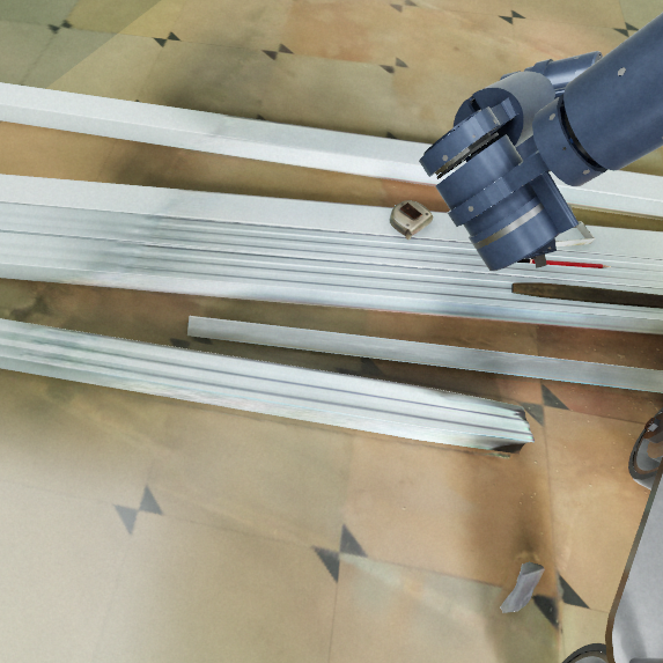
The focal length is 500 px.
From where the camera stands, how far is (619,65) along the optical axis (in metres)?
0.416

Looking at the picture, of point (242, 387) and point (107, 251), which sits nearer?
point (242, 387)

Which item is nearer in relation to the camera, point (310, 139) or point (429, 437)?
point (429, 437)

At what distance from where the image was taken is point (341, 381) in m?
0.811

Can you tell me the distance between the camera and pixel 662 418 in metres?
0.779

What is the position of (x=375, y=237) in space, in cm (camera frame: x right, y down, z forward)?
(7.4, -17.4, 100.5)

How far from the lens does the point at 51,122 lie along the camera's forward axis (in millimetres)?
1129

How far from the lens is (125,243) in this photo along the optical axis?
0.923 meters

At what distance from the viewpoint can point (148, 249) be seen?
922 millimetres

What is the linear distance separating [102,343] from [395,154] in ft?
2.385

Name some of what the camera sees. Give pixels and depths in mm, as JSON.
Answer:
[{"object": "dark steel file", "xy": [634, 301], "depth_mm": 984}, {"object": "long silvery strip", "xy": [300, 338], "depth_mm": 888}, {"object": "molding strip", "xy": [227, 387], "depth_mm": 779}]

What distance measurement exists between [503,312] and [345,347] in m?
0.295

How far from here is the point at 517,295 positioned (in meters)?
0.968

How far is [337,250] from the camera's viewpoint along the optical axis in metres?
0.977

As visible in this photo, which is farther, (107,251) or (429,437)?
(107,251)

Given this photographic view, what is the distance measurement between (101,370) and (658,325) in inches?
37.96

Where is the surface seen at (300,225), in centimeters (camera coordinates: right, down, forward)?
(-6.8, -20.2, 100.0)

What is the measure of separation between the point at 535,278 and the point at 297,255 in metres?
0.429
